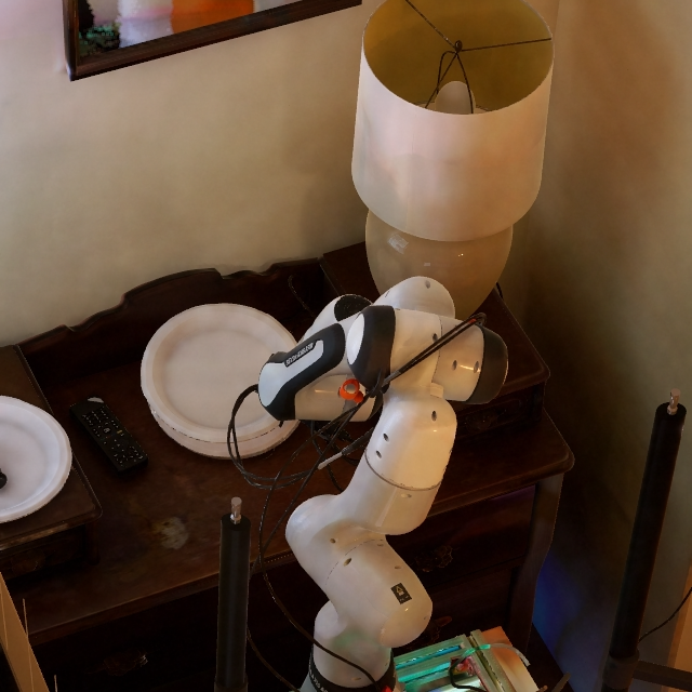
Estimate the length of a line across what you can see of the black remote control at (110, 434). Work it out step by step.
Actual size: about 5.9 cm
Opposite edges: (95, 447), (123, 425)
Size in pixels = sqrt((123 - 95)^2 + (447 - 425)^2) = 36 px
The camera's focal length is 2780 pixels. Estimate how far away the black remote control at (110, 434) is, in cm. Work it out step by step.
Depth = focal length * actual size / size in pixels = 2780 * 5.9 / 36 = 455.6 cm
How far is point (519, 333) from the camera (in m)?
4.445
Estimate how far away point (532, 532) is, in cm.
453.3
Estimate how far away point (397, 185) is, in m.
4.110
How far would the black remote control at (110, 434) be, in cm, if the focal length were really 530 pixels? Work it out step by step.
Depth = focal length * actual size / size in pixels = 530 * 5.9 / 36 = 86.9 cm
